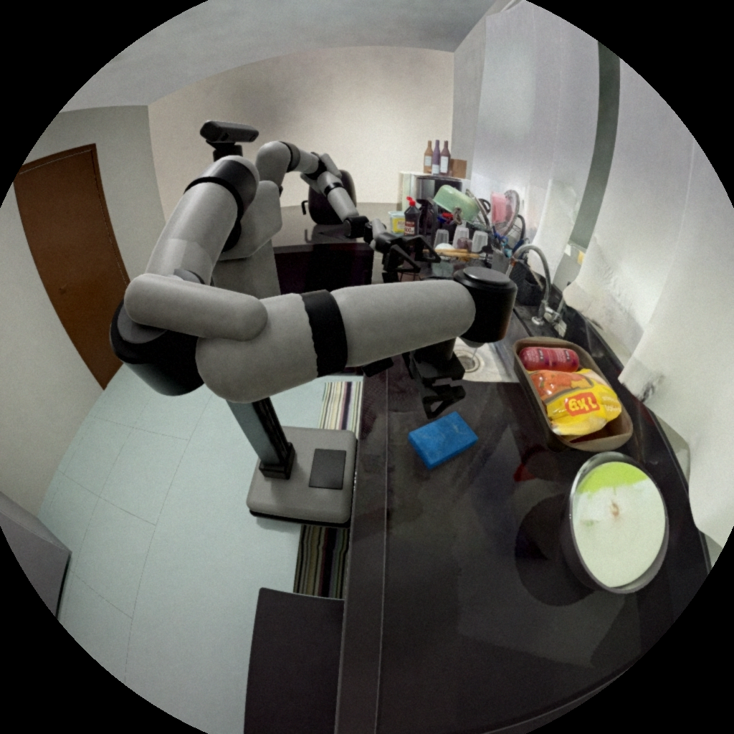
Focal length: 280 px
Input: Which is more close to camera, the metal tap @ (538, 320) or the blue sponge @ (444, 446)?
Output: the blue sponge
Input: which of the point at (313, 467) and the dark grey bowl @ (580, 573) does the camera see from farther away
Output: the point at (313, 467)
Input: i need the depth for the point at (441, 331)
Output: 21.3 centimetres
